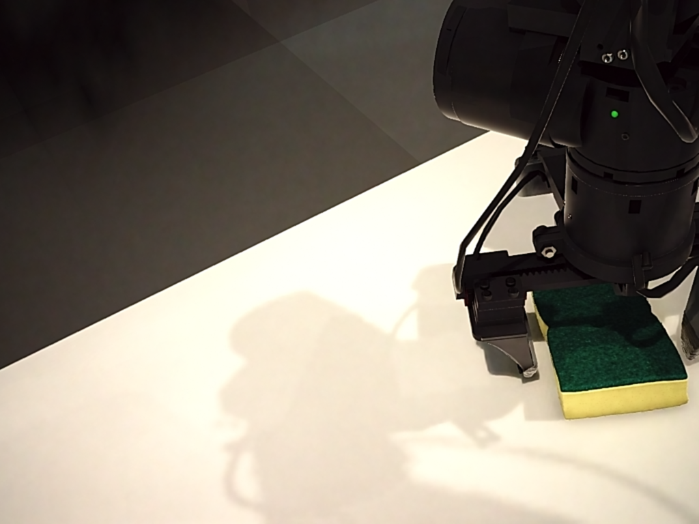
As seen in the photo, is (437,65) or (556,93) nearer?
(556,93)

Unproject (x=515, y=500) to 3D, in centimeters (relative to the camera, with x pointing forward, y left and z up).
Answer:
(38.5, -9.1, -13.1)

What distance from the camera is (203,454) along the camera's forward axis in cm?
43.8

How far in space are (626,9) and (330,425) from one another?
0.962 ft

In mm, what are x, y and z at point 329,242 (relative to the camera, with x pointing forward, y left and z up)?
(557, 16, 15)

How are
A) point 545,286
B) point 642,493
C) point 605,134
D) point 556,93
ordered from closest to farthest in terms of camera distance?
point 556,93
point 605,134
point 545,286
point 642,493

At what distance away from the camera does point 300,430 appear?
43.8 cm

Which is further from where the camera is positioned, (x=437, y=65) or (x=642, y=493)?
(x=642, y=493)

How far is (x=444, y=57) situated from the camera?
31.4 centimetres

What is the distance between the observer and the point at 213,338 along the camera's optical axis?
1.656 feet

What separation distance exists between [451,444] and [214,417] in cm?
15.5

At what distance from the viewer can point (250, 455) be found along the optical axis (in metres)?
0.43

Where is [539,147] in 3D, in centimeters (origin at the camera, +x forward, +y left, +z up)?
(41.9, -11.4, 6.8)

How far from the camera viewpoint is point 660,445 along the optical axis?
0.39m

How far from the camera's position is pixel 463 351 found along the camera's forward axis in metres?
0.46

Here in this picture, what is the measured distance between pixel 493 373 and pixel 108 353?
275mm

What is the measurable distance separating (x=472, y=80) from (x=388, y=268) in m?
0.23

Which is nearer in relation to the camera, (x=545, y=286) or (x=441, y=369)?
(x=545, y=286)

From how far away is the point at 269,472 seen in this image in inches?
16.59

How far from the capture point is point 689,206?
0.31 metres

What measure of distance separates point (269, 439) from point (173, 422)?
0.227 feet

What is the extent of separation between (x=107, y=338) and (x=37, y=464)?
10.4cm

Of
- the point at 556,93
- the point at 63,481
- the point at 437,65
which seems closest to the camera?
the point at 556,93
